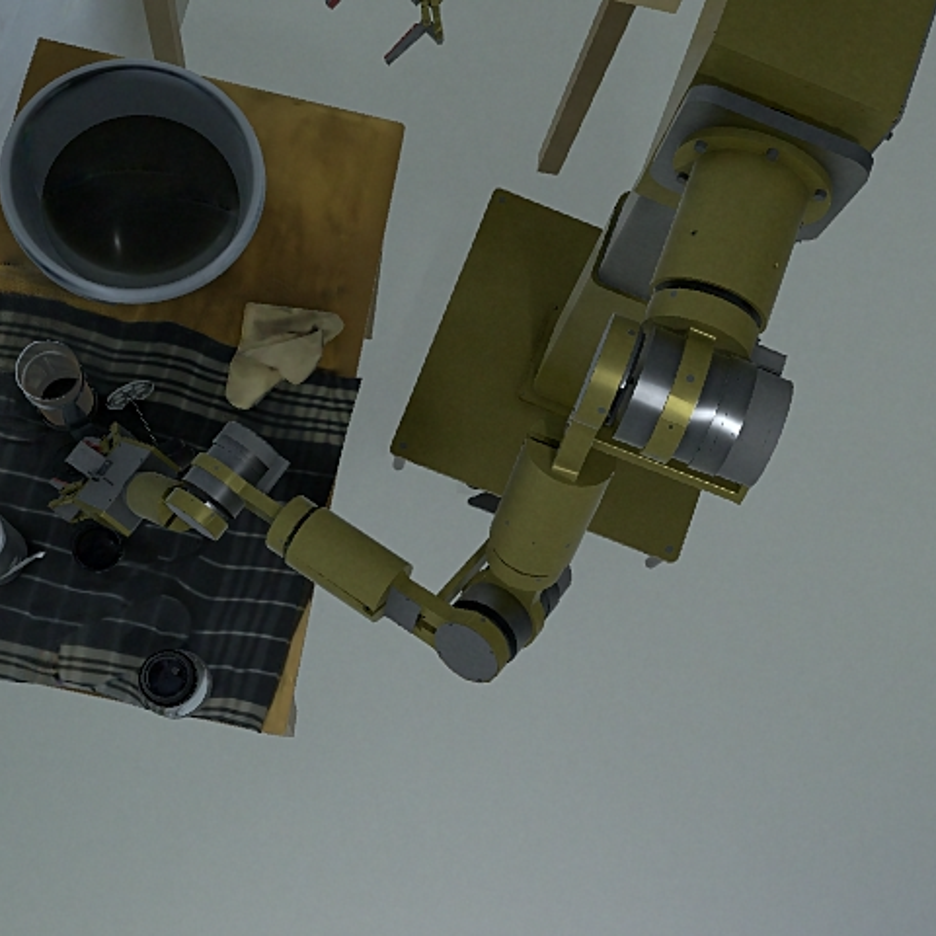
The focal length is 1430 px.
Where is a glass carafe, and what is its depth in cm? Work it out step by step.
Location: (55, 363)
Opposite edges: (33, 406), (87, 377)
Span in pixels = √((87 − 33)² + (406 − 377)²) = 61 px
True span ≈ 7.0 cm
Depth = focal length × true span ÷ span in pixels = 1430 × 7.0 ÷ 61 = 164.1 cm
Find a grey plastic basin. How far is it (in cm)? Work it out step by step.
Location: (123, 135)
Opposite edges: (4, 212), (261, 148)
Span in pixels = √((261 − 4)² + (212 − 148)²) = 265 px
True span ≈ 31.3 cm
Depth = focal length × true span ÷ span in pixels = 1430 × 31.3 ÷ 265 = 168.9 cm
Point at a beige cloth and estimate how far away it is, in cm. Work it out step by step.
Location: (260, 355)
Opposite edges: (238, 348), (315, 368)
Span in pixels = √((315 − 238)² + (368 − 348)²) = 80 px
True span ≈ 10.3 cm
Depth = focal length × true span ÷ span in pixels = 1430 × 10.3 ÷ 80 = 184.1 cm
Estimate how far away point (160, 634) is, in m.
1.743
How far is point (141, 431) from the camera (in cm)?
179.3
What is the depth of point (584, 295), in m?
1.908
